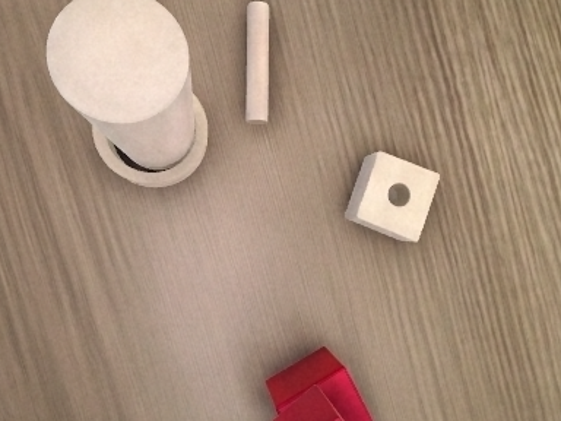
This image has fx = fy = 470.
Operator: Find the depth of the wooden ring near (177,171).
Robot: 0.176 meters
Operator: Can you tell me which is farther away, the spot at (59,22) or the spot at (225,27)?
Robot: the spot at (225,27)
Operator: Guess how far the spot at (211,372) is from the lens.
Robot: 0.193 meters
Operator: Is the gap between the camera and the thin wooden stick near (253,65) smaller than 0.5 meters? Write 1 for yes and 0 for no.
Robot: 1
